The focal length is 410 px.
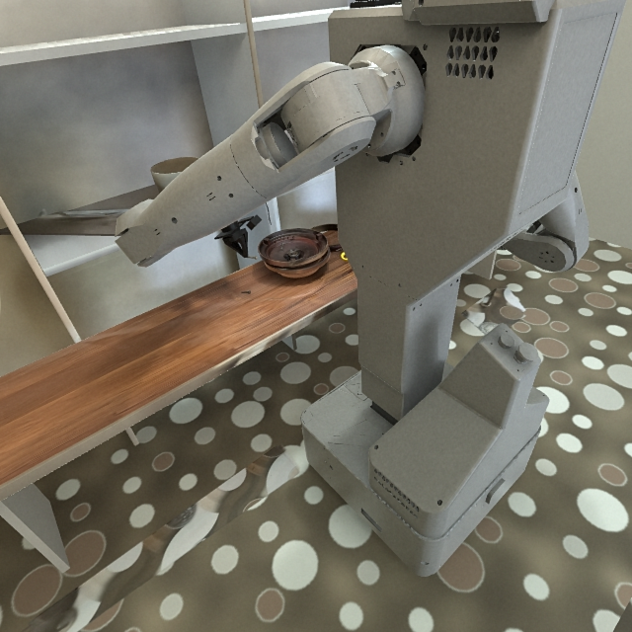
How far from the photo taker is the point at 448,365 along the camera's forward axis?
1.33 meters

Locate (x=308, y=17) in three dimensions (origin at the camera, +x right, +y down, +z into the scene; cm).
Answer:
(-2.2, -87.1, 121.0)

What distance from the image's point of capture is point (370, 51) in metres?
0.61

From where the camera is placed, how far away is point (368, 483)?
103.6cm

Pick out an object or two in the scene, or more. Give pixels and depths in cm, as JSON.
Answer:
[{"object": "reddish-brown round metal dish", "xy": [313, 241], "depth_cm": 143.3}]

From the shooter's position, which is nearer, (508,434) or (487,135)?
(487,135)

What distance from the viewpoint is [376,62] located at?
59.7 centimetres

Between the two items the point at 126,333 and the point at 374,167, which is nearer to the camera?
the point at 374,167

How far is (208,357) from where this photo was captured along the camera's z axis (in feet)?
3.54

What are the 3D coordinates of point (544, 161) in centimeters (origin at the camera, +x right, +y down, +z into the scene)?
(32.3, -21.8, 58.6)

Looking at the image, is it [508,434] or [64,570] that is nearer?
[508,434]

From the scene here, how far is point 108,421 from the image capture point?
937mm

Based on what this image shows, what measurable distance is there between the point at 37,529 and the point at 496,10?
142.9cm

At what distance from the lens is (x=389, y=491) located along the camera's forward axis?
3.119ft

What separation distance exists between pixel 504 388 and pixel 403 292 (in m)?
0.27

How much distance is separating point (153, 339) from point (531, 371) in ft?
3.09

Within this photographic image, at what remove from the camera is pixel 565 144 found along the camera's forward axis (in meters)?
0.60

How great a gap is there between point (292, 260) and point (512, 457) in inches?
32.06
